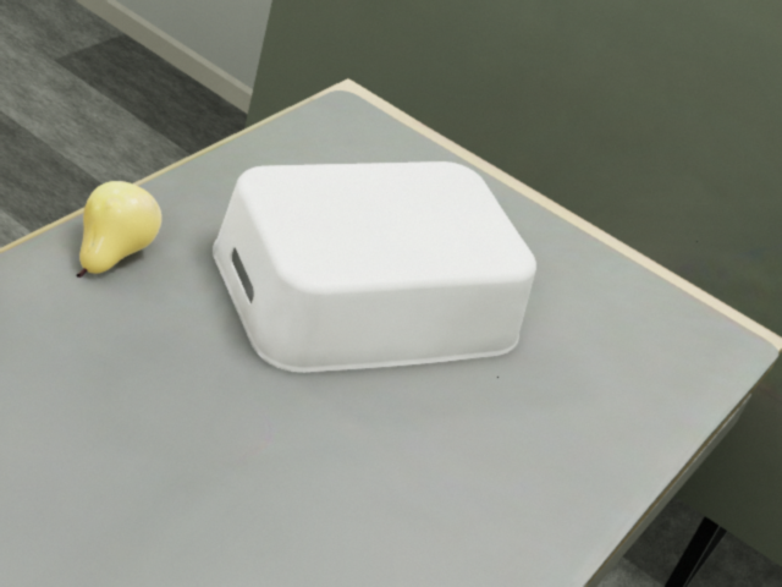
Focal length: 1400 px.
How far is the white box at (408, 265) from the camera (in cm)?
132.0
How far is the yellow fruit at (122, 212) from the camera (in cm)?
127.9
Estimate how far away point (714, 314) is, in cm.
149.1
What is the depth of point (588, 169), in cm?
193.5
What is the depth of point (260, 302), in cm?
125.6
